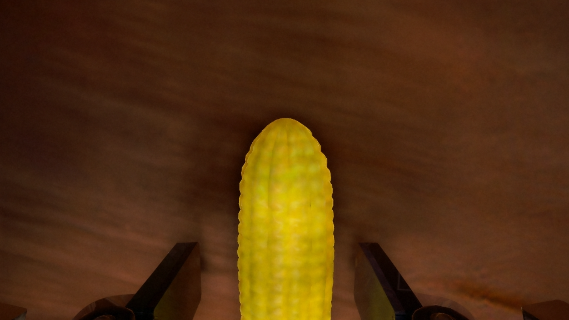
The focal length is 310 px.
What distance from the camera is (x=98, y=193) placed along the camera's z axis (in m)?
0.111

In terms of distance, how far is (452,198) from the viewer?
11.2 cm

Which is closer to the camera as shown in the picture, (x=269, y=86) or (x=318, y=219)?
(x=318, y=219)

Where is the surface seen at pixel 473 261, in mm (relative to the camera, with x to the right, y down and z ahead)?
(71, 38, 116)

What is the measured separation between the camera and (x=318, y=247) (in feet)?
0.279

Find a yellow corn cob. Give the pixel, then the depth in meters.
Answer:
[283,271], 0.084 meters

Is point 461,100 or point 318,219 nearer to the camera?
point 318,219

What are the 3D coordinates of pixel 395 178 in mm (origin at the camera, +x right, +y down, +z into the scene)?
(39, 6, 110)

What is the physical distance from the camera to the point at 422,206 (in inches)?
4.42

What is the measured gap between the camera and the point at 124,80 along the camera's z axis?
10.4 centimetres

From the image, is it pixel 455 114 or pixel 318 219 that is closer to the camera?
pixel 318 219

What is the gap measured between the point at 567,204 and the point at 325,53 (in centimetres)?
10.3

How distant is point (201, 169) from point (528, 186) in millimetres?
116

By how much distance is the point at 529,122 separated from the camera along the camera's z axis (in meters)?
0.107

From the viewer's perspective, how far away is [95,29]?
3.99 inches

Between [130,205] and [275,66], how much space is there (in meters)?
0.071

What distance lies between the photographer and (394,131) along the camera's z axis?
107 millimetres

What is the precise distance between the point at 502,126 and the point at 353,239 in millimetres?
65
